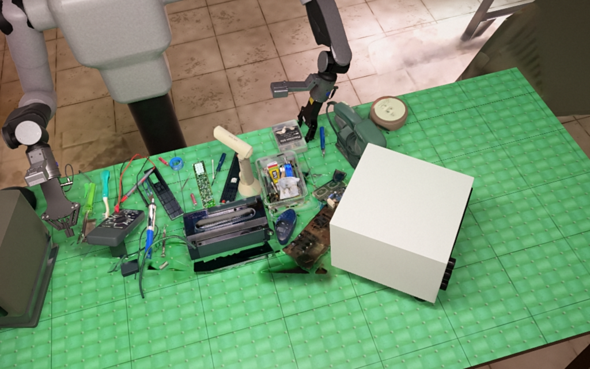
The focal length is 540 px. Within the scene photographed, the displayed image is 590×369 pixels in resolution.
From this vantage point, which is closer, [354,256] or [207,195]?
[354,256]

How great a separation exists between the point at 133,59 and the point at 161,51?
76 mm

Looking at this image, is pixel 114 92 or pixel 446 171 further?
pixel 114 92

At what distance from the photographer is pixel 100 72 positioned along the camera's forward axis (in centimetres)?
146.1

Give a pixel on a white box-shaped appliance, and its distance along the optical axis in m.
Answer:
(412,243), 1.125 m

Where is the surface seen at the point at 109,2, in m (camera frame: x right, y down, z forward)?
(-0.442, -0.432, 1.273)

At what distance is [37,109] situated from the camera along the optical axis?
136.3 centimetres

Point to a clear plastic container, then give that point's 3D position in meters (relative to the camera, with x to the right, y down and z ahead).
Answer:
(260,162), at (-0.101, -0.064, 1.579)

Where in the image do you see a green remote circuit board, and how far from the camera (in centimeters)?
(204, 195), 155.1 centimeters

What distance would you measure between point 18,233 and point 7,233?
4.5 centimetres

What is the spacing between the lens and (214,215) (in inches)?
56.19

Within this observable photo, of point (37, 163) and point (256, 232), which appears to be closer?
point (37, 163)

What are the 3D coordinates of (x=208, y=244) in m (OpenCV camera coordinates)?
(-0.225, 0.155, 1.390)

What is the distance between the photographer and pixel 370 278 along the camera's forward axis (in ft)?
4.228

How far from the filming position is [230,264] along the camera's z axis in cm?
137.9

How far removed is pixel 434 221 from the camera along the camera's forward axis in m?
1.154

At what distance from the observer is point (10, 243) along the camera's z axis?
1247 millimetres

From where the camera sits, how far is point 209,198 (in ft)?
5.063

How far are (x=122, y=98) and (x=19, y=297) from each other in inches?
23.40

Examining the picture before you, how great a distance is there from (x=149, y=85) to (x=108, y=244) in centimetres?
46.5

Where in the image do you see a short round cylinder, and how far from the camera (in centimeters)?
[389, 119], 162.9 centimeters

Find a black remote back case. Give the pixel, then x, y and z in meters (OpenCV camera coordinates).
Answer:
(170, 200), at (-0.361, 0.046, 1.549)
